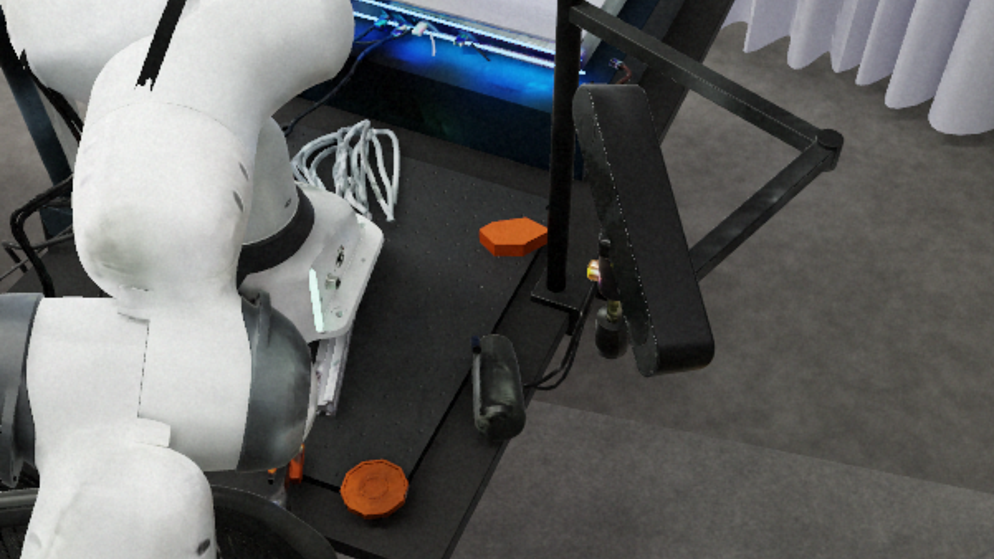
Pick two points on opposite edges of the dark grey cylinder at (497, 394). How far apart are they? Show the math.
True size ≈ 11.7 cm
Edge pixels: (492, 334), (502, 441)
Size in the image = √((502 - 492)² + (441 - 334)²) = 107 px
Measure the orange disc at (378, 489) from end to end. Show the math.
True size ≈ 6.4 cm
Edge pixels: (340, 489), (408, 489)
Size in the image = 408 - 340 = 68 px
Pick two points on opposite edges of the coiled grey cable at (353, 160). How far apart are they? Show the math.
True size ≈ 12.0 cm
Edge pixels: (314, 140), (398, 183)
Size in the image = √((398 - 314)² + (183 - 140)²) = 94 px
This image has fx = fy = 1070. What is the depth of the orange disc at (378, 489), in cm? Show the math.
Distance = focal length × true size / size in the image = 1070 × 6.4 / 68 = 100.7 cm
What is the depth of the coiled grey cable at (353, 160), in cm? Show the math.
Distance = focal length × true size / size in the image = 1070 × 12.0 / 94 = 136.6 cm
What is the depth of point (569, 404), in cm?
204.9
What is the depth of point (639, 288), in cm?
57.1
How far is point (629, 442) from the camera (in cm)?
200.5
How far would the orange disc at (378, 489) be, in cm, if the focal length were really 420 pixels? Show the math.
Distance = focal length × true size / size in the image = 420 × 6.4 / 68 = 39.5 cm
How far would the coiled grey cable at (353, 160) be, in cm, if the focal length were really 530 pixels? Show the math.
Distance = focal length × true size / size in the image = 530 × 12.0 / 94 = 67.7 cm
